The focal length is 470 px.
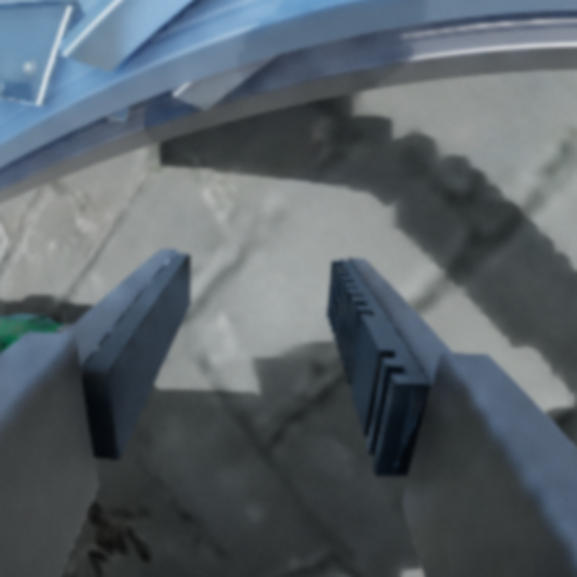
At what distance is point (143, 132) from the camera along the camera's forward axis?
31.6cm

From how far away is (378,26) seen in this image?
196mm

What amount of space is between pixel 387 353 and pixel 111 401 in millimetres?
31

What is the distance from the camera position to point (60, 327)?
1.194ft

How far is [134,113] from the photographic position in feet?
1.030

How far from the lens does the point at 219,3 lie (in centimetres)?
19.8

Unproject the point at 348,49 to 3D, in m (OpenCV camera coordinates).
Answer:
(0.036, -0.138, 0.248)

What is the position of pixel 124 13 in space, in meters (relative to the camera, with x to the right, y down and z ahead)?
(-0.071, -0.128, 0.183)

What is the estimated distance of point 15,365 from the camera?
35mm

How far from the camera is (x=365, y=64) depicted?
24.5cm

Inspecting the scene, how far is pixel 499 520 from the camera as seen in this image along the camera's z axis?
28 millimetres

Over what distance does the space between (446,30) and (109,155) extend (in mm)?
267

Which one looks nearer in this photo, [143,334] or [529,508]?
[529,508]

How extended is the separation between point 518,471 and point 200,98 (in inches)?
11.05

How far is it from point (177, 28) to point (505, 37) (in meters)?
0.168

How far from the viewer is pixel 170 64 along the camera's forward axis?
218 millimetres

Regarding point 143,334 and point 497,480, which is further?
point 143,334

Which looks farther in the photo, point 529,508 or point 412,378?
point 412,378

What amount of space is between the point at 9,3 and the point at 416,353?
14.72 inches

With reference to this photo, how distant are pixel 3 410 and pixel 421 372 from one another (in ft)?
0.132

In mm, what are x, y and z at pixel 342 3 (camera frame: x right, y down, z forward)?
(25, -121, 176)
